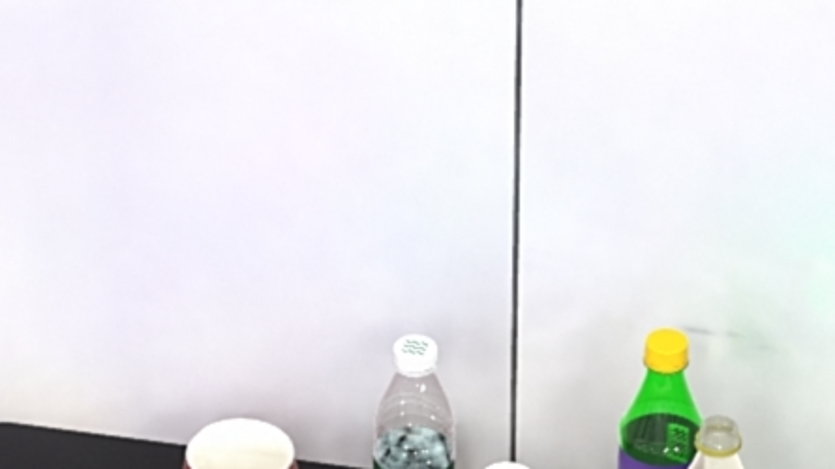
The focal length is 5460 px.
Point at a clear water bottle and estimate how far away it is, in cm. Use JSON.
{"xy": [408, 419], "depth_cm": 393.7}
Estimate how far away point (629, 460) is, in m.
3.86
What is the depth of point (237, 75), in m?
3.90
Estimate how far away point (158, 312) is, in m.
4.06
